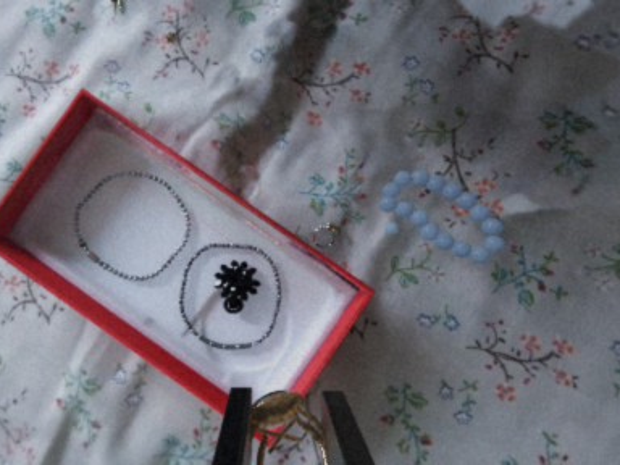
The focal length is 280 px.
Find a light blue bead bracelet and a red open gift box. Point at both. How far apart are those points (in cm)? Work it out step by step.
Light blue bead bracelet: pixel (446, 241), depth ≈ 17.9 cm
Red open gift box: pixel (136, 222), depth ≈ 16.3 cm
Offset in the image plane ≈ 18.9 cm
Depth offset = 17.9 - 16.3 = 1.6 cm
Distance = sqrt(offset in the image plane^2 + depth offset^2) = sqrt(18.9^2 + 1.6^2) = 19.0 cm
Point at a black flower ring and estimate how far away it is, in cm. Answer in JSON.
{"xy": [239, 283], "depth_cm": 15.1}
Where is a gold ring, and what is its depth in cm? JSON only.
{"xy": [278, 402], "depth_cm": 8.4}
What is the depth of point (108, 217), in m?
0.163
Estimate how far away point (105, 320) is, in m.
0.143
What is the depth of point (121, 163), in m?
0.163
